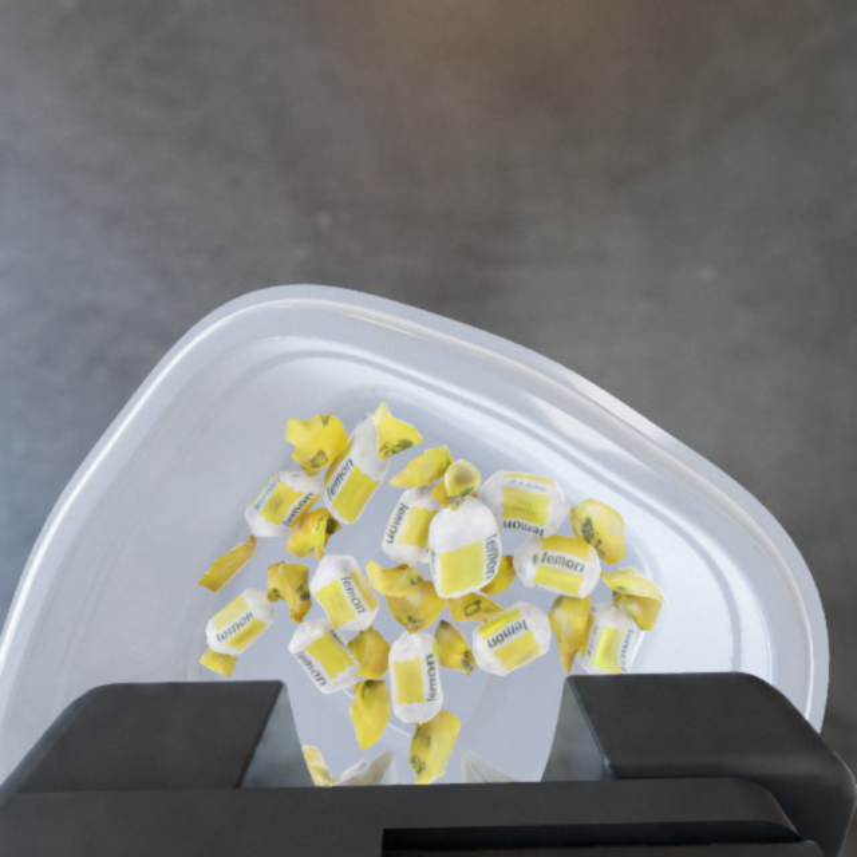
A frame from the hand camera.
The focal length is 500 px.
Operator: how far from the sweet at 435,738 are the gripper tips right now
(A) 1.0 in (B) 0.6 in
Robot: (B) 0.6 in
Operator: How big is the gap between the gripper tips and the point at 297,158?
(A) 7.8 in (B) 13.1 in
Robot: (A) 7.8 in
Operator: how far up or down should you move the gripper, in its own frame, to line up on the point at 376,275?
(A) up: 5.2 in (B) down: 5.2 in
Robot: (A) up: 5.2 in
Operator: How far forward along the gripper's pointing direction does the point at 376,275 sit relative to the gripper's fingertips?
(A) 2.8 in (B) 1.1 in (C) 1.8 in
Robot: (A) 2.8 in
Operator: gripper has to go right for the point at 376,275?
(A) Yes (B) No
Robot: (B) No
Operator: What's the planar correction from the current tool axis to the point at 780,395?
(A) left: 4.3 in, then down: 3.8 in (B) right: 4.3 in, then down: 3.8 in (C) left: 4.3 in, then up: 3.8 in (D) right: 4.3 in, then up: 3.8 in
Robot: (D) right: 4.3 in, then up: 3.8 in
